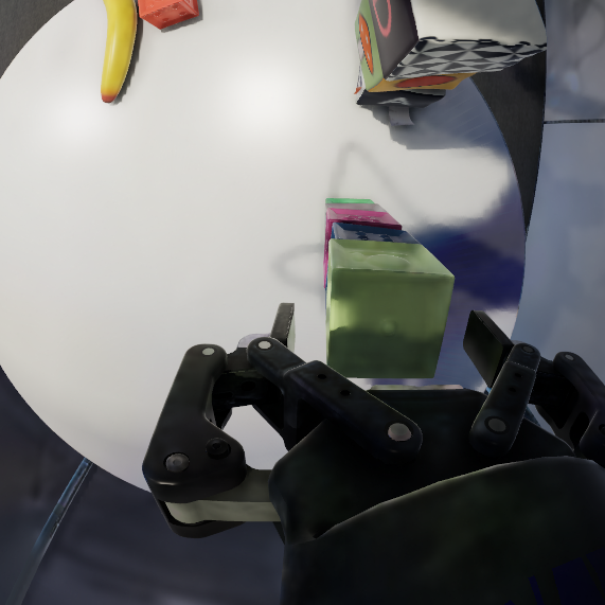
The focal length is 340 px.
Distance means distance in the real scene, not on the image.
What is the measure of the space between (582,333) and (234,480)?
42.40 inches

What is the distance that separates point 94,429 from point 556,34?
5.838ft

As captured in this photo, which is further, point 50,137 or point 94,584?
point 94,584

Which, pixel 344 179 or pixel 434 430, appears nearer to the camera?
pixel 434 430

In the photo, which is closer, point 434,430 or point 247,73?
point 434,430

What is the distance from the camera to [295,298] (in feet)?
1.43

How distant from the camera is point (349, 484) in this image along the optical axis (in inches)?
2.54

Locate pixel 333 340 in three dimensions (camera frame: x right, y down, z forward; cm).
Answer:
(1.4, 1.7, 14.9)

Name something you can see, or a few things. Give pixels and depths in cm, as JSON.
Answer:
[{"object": "lime green cube", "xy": [381, 330], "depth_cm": 14.8}, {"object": "magenta cube", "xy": [351, 217], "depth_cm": 25.6}, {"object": "yellow banana", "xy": [118, 55], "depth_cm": 28.5}]

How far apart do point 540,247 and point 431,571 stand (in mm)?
1283

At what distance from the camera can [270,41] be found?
0.31 m

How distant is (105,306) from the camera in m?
0.46

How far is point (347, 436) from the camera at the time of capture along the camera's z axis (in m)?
0.08

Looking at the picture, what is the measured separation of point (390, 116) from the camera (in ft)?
1.09

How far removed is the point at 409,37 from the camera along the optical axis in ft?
0.42

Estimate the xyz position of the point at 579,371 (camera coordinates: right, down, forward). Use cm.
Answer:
(10.1, 2.5, 9.4)

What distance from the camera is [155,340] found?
475 millimetres

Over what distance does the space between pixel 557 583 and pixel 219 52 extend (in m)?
0.45
